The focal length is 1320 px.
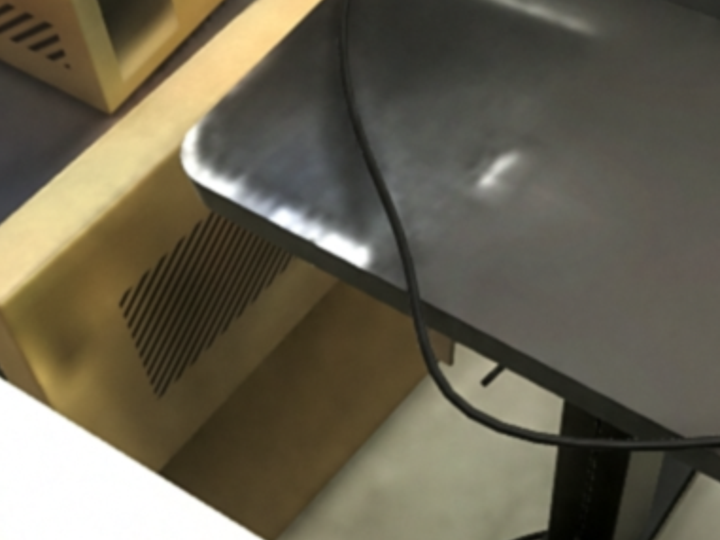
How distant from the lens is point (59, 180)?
0.731 metres

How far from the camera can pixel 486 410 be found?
51.63 inches

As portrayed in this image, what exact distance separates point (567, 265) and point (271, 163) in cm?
10.4

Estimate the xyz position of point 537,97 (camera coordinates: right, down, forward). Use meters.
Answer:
(0.059, -0.058, 0.454)

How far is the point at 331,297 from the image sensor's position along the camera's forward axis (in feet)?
3.524

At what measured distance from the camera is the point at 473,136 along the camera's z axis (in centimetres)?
44.5

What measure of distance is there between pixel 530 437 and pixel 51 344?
1.401 ft

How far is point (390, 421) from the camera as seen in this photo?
4.295ft

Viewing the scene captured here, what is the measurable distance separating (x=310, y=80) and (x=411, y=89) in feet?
0.117

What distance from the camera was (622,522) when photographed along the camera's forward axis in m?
1.019

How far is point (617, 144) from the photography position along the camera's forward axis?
0.439 metres

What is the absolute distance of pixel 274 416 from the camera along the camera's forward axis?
1.100 metres

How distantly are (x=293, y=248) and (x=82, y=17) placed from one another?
1.034 ft

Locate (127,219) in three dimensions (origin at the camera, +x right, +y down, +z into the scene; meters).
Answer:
(-0.131, -0.028, 0.737)

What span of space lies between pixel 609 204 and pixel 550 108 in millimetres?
45

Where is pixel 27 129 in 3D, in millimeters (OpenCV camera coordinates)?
(-195, -83, 757)

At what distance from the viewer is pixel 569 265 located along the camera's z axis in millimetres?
410
